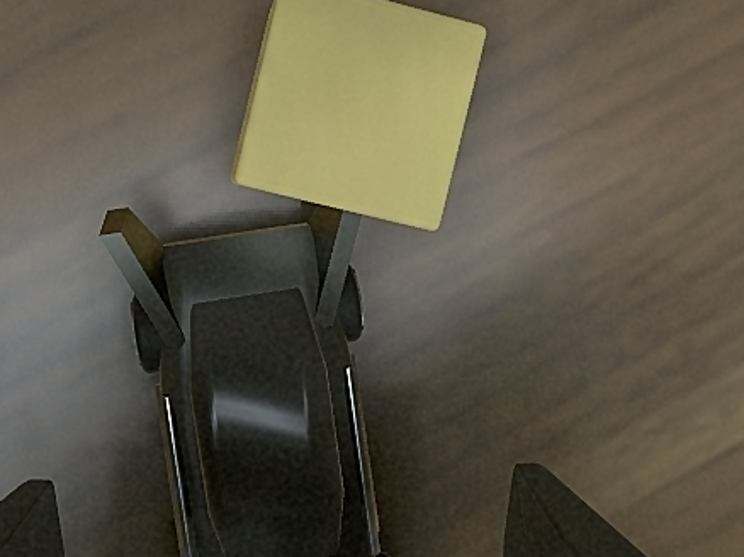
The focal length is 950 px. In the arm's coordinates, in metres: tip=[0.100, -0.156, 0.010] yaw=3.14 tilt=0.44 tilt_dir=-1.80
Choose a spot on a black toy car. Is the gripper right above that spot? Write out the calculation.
Black toy car: pixel (253, 542)
Going straight down, the gripper lands at: (275, 481)
Gap right in the picture ≈ -0.002 m
Gap up in the picture ≈ -0.009 m
Picture right, in the arm's axes = (cos(yaw), sin(yaw)) = (cos(3.14), sin(3.14)) = (-1.000, 0.002)
Picture up, in the arm's axes = (-sin(yaw), cos(yaw)) = (-0.002, -1.000)
Move = gap right * picture right + gap up * picture up = -0.002 * (-1.000, 0.002) + (-0.009) * (-0.002, -1.000) = (0.002, 0.009) m
New position = tip + move = (0.100, -0.156) + (0.002, 0.009) = (0.102, -0.147) m
Length of the move = sqrt(0.002^2 + 0.009^2) = 0.009 m
Lined up (within 0.02 m)? 0.009 < 0.02, so yes
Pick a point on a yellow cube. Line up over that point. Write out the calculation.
Yellow cube: pixel (343, 118)
Going straight down, the gripper lands at: (275, 481)
Gap right in the picture ≈ 0.008 m
Gap up in the picture ≈ 0.046 m
Picture right, in the arm's axes = (cos(yaw), sin(yaw)) = (cos(3.14), sin(3.14)) = (-1.000, 0.002)
Picture up, in the arm's axes = (-sin(yaw), cos(yaw)) = (-0.002, -1.000)
Move = gap right * picture right + gap up * picture up = 0.008 * (-1.000, 0.002) + 0.046 * (-0.002, -1.000) = (-0.008, -0.046) m
New position = tip + move = (0.100, -0.156) + (-0.008, -0.046) = (0.092, -0.202) m
Length of the move = sqrt((-0.008)^2 + (-0.046)^2) = 0.047 m
Lined up before moving (within 0.02 m)? 0.047 >= 0.02, so no
